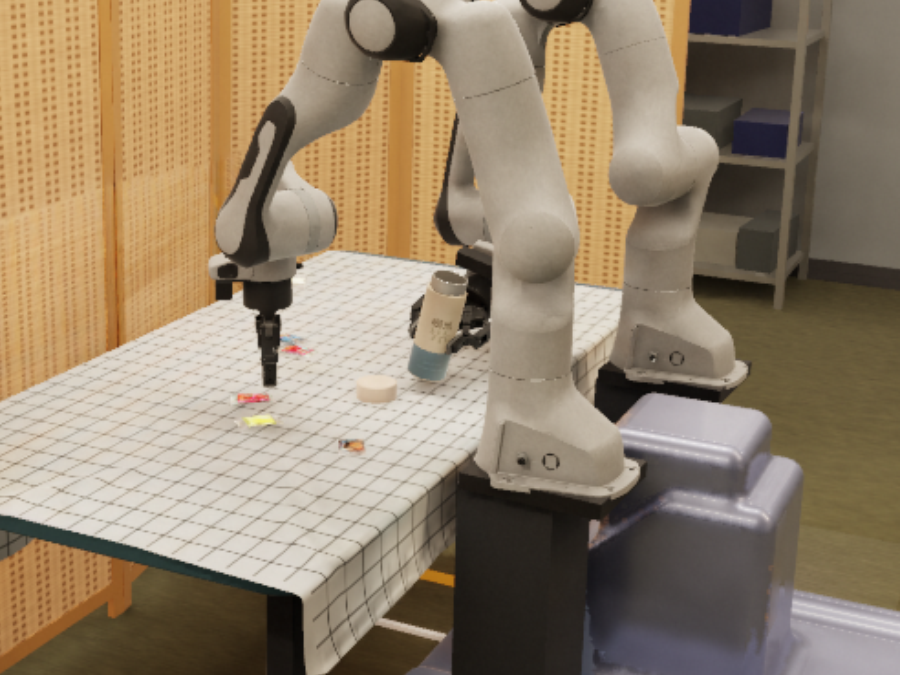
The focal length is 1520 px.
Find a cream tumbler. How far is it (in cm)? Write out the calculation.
Position in the image: (428, 353)
Edge pixels: (424, 380), (451, 271)
Span in the image = sqrt((451 - 424)**2 + (380 - 271)**2) = 112 px
Physical span ~ 17.6 cm
Depth = focal length * physical span / span in the image = 1520 * 17.6 / 112 = 238.9 cm
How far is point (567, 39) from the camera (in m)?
3.492
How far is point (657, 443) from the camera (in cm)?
214.7
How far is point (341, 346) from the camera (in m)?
2.601
